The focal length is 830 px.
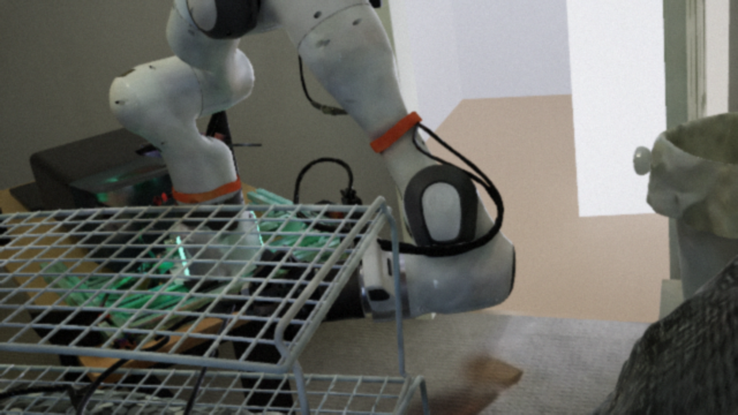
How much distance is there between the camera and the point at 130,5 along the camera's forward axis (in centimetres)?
264.8

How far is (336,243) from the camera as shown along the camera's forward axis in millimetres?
1559

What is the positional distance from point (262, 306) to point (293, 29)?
0.342 meters

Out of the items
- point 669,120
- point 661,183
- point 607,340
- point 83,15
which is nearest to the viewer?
point 661,183

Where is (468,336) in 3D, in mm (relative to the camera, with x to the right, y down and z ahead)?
(311, 401, 2601)

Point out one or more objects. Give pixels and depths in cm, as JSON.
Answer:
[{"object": "white wire rack", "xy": [275, 408], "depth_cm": 81.2}]

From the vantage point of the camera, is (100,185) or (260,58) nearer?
(100,185)

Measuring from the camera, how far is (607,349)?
2.423 m

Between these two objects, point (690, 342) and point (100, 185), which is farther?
point (100, 185)

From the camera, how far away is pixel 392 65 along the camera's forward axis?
1044 mm

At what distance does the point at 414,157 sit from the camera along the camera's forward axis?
110.5 centimetres

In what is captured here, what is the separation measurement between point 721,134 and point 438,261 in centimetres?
52.2

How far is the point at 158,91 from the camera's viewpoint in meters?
1.317

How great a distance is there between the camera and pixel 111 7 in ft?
8.784

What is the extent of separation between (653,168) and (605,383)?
128.4 centimetres

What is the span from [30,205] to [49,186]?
333 millimetres

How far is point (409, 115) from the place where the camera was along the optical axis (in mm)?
1105

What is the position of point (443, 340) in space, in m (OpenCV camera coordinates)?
(0.231, 0.414, 2.597)
